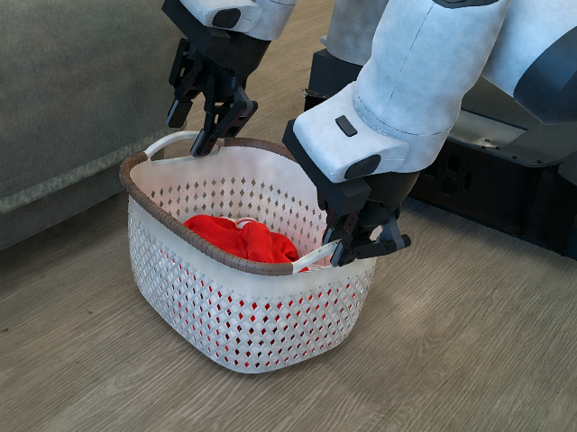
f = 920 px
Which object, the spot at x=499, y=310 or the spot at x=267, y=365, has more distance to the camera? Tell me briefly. Looks like the spot at x=499, y=310.
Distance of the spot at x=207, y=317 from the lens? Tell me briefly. Maybe 0.940 m.
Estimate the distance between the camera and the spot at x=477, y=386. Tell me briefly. 1.005 m.
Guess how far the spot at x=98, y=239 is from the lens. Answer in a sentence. The depth is 1.182 m.
